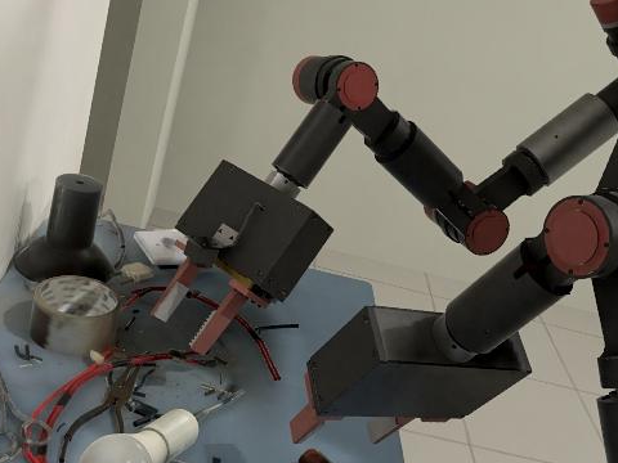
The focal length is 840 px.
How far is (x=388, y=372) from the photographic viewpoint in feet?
1.864

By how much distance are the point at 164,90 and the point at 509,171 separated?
1736 millimetres

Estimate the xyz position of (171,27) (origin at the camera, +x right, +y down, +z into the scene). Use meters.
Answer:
(-0.409, -0.609, 2.522)

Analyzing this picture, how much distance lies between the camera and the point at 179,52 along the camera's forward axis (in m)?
2.615

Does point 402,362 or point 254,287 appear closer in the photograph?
point 402,362

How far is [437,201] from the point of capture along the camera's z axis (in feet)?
3.131

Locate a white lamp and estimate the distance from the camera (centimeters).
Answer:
(180, 436), 72.5 centimeters

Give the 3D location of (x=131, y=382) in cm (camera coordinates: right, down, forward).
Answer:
(-16.9, 14.4, 81.1)

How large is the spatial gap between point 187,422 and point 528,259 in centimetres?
36.0

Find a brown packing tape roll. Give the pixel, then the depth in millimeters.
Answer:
(103, 299), 900 millimeters

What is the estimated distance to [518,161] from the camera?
3.418ft

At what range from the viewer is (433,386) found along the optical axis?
0.606 metres

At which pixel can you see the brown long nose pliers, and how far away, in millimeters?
(121,395), 789 millimeters

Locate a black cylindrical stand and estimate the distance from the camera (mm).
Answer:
(74, 237), 963 mm

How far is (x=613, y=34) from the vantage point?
1.043 meters

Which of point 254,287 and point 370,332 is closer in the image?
point 370,332

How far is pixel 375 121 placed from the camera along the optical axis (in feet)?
2.983

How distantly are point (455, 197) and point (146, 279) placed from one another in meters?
0.381

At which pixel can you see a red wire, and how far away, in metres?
[271, 365], 0.907 metres

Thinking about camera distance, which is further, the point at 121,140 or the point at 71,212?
the point at 121,140

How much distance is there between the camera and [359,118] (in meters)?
0.900

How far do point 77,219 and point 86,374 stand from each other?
21.8 centimetres
